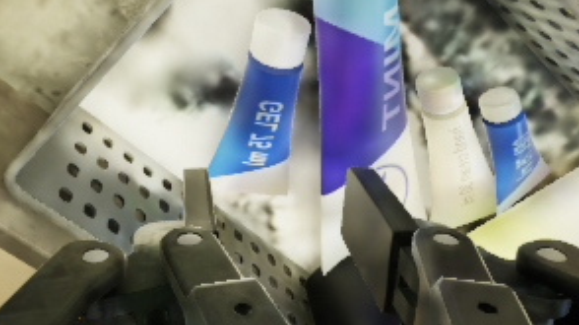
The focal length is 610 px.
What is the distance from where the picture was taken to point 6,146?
0.19 meters

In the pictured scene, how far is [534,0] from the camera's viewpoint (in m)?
0.21

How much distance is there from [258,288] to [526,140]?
18.4 cm

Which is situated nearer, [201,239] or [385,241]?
[201,239]

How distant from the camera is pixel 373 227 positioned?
152 millimetres

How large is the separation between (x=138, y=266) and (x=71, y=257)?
0.01 meters

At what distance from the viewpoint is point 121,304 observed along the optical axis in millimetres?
112

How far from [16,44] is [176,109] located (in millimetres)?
65

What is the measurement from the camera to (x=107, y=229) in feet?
0.65

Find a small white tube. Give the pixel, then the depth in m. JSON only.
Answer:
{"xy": [450, 125], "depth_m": 0.240}

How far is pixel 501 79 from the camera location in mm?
255

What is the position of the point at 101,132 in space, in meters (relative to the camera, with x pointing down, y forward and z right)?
(-0.011, 0.226, -0.072)

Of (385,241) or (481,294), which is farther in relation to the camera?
(385,241)

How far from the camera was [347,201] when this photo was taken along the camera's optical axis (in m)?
0.17

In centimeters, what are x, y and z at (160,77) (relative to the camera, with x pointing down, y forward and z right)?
(-3.2, 22.6, -4.9)

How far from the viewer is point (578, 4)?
18.1cm

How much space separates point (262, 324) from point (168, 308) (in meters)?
0.03

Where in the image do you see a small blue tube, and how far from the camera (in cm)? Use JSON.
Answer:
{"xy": [509, 168], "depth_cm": 26.2}
